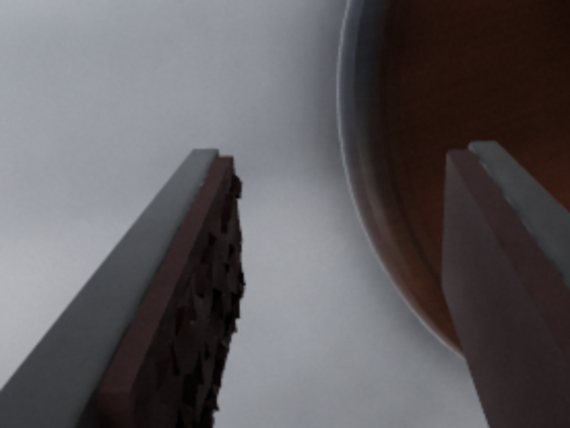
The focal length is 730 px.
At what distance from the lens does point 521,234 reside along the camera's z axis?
65 mm

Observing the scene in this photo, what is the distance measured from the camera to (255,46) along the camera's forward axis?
0.540 ft

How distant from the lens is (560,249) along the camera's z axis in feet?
0.196

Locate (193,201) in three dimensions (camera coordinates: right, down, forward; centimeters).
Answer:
(-1.0, -0.1, 7.7)

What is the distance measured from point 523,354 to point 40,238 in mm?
121

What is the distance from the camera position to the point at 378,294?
0.589 feet

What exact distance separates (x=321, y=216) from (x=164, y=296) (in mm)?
118

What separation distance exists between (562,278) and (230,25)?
121 millimetres

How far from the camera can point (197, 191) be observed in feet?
0.261

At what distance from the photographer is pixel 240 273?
0.096m

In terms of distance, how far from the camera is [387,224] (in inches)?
6.18

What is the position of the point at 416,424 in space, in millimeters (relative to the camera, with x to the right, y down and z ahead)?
(34, 54, 186)

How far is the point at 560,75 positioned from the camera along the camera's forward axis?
17.3 centimetres

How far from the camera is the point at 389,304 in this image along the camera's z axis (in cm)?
18.1

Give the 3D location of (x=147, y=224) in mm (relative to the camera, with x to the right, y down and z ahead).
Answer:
(-13, 1, 69)
